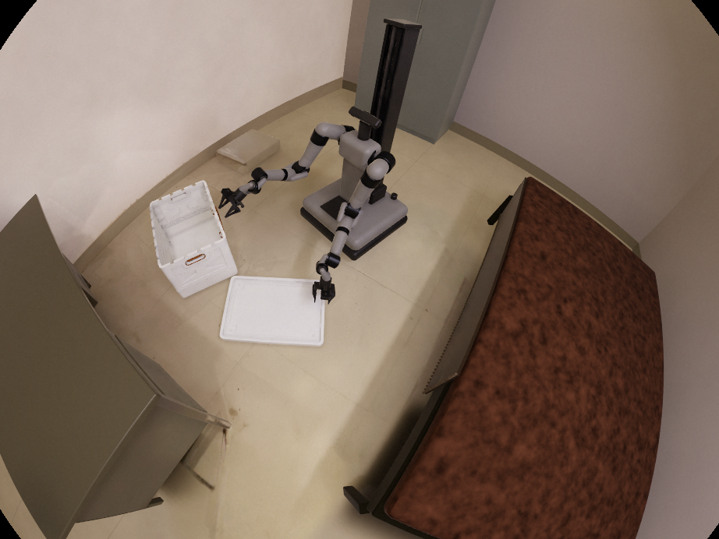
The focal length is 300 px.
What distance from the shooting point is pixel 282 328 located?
1.418 meters

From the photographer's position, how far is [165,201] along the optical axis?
4.834 feet

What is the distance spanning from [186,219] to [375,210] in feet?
3.906

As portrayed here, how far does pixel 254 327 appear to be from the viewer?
1.399 m

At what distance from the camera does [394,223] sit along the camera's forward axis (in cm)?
173.6

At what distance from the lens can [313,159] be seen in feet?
4.762

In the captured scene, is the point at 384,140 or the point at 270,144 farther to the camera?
the point at 270,144

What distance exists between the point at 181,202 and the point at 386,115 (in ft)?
4.192

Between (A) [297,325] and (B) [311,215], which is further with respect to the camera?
(B) [311,215]

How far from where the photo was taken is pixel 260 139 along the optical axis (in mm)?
2168

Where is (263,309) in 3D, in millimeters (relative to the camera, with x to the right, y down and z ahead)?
(-495, 204, 1459)

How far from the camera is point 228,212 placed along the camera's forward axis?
4.192 ft

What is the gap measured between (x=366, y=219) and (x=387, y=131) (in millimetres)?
508

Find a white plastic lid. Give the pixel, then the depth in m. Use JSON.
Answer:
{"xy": [288, 323], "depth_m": 1.437}

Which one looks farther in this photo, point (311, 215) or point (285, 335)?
point (311, 215)

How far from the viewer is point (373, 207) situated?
1705mm

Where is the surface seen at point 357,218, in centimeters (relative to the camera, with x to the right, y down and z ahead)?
(-1.0, -25.3, 145.6)

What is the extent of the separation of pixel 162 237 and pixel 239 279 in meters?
0.559
